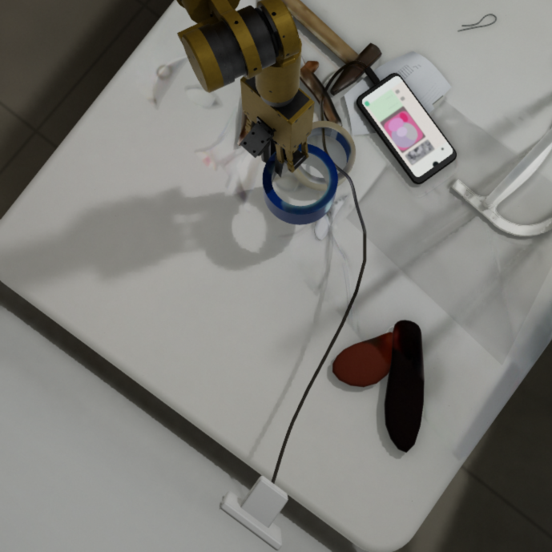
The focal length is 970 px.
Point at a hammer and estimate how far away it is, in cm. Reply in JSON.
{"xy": [309, 19], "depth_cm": 149.2}
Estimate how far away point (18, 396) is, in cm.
86.8
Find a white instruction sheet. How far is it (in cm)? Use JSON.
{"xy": [428, 78], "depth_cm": 149.6}
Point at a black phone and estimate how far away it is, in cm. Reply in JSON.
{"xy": [428, 145], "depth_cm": 147.6}
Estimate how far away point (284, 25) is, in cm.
95.5
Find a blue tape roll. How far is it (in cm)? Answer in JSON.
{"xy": [316, 209], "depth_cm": 132.0}
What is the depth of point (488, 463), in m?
2.158
